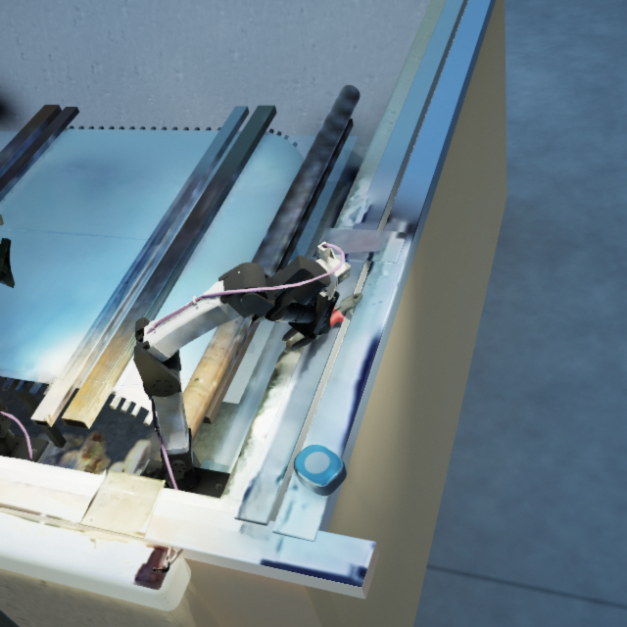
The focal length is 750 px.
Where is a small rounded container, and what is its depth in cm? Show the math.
Position in the image: (324, 462)
Edges: (300, 450), (337, 487)
Span in pixels = sqrt((337 - 300)^2 + (487 - 450)^2) = 52 px
True span ≈ 8.9 cm
Distance from the camera = focal length * true span / span in pixels = 750 * 8.9 / 52 = 128.4 cm
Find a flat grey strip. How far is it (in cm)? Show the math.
Position in the image: (369, 242)
Edges: (319, 241), (402, 247)
Span in pixels = sqrt((402 - 319)^2 + (247 - 241)^2) = 83 px
True span ≈ 19.5 cm
Distance from the camera = focal length * true span / span in pixels = 750 * 19.5 / 83 = 176.2 cm
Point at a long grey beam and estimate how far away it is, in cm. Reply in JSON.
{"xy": [52, 408], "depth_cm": 200.7}
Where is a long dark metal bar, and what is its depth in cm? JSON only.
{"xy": [5, 184], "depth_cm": 285.5}
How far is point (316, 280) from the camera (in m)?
1.267
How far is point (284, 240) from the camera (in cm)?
222.6
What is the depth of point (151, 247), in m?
2.411
